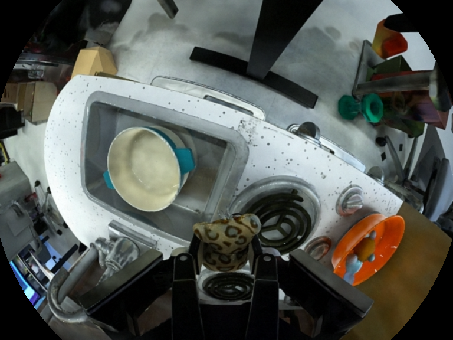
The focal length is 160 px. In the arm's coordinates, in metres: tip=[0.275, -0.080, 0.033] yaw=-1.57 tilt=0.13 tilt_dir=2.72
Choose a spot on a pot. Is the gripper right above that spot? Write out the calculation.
Pot: pixel (134, 164)
Going straight down, the gripper lands at: (228, 198)
Gap right in the picture ≈ -0.169 m
Gap up in the picture ≈ 0.022 m
Picture right, in the arm's axes = (cos(yaw), sin(yaw)) = (cos(-1.57), sin(-1.57)) = (0.001, -1.000)
Picture up, in the arm's axes = (-sin(yaw), cos(yaw)) = (1.000, 0.001)
Move = gap right · picture right + gap up · picture up = -0.169 · (0.001, -1.000) + 0.022 · (1.000, 0.001) = (0.022, 0.169) m
Target = tip + move = (0.275, -0.080) + (0.022, 0.169) = (0.297, 0.089) m
Length of the move = √(0.022² + 0.169²) = 0.170 m
Lined up (within 0.02 m)? 0.170 ≥ 0.02, so no
